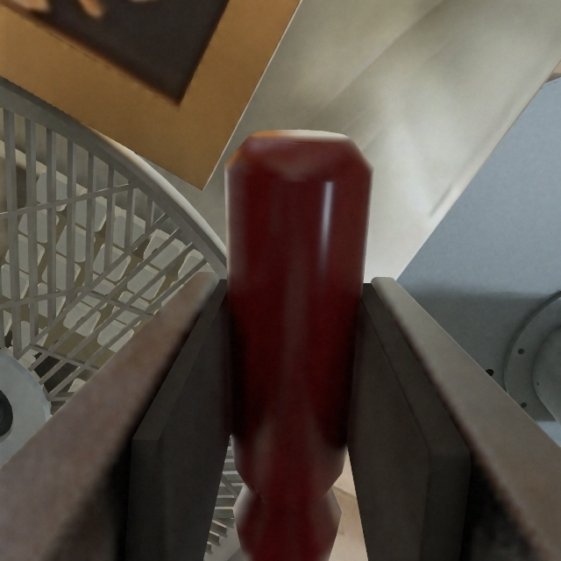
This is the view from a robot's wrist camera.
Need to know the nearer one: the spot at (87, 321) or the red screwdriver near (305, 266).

The red screwdriver near (305, 266), I think.

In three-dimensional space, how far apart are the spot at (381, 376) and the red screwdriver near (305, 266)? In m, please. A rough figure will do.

It comes to 0.02 m.

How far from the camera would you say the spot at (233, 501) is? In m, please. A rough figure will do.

I'd say 0.30 m.

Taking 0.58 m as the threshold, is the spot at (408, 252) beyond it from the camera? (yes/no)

no

